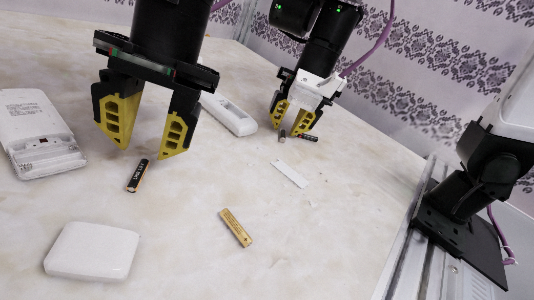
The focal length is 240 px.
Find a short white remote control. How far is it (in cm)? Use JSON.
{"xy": [30, 157], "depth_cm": 22.1}
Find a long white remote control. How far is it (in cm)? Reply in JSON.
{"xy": [218, 104], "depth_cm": 39.6}
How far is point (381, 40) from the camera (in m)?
0.287
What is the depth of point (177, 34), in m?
0.183
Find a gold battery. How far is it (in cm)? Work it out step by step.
Position in the image: (235, 227)
Opposite edges: (221, 210), (250, 245)
Span in pixels = sqrt((250 - 221)^2 + (245 - 210)^2) = 45 px
Actual span: about 4.5 cm
Distance from the camera = focal length * actual span / span in pixels = 240 * 4.5 / 45 = 24.0 cm
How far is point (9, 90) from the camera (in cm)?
25.9
